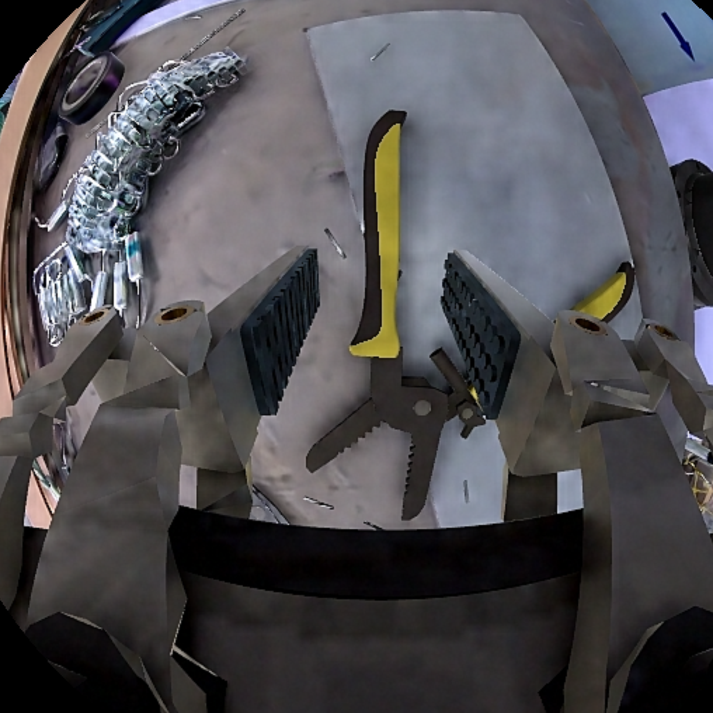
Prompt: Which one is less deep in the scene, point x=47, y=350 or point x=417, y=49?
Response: Point x=417, y=49.

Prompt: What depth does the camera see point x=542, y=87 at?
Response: 0.108 m.

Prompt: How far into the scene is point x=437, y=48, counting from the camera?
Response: 0.109 m.

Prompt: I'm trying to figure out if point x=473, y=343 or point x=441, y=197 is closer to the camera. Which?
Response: Point x=473, y=343.

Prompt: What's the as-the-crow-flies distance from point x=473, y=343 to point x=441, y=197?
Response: 0.091 m.

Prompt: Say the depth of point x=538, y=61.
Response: 0.104 m.

